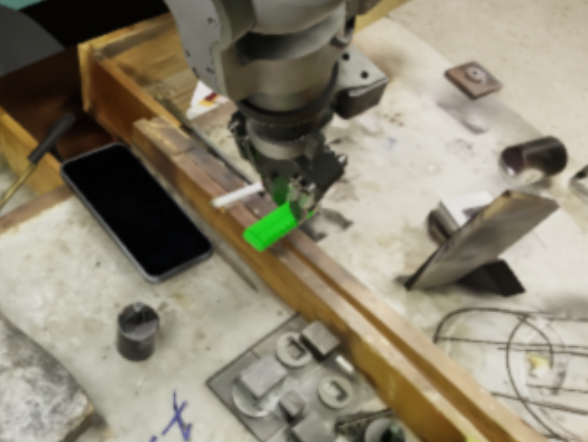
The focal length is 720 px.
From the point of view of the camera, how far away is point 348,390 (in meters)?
0.625

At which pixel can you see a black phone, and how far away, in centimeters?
[156,252], 66.1 centimeters

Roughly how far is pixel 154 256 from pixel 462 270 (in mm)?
300

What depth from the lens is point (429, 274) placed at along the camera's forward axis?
68.4 cm

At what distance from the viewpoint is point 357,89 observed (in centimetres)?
51.1

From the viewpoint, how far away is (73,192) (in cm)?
70.1

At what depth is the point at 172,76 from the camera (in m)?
1.035

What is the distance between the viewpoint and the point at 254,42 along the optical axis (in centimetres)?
39.7

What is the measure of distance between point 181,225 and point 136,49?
36.3 cm

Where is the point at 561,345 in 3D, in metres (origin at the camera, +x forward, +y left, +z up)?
(0.708, -0.271, -0.126)

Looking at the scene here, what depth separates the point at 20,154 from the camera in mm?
831

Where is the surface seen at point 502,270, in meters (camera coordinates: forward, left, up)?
(0.731, -0.215, -0.052)

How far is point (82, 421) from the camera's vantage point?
534mm

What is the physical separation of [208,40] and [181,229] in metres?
0.346
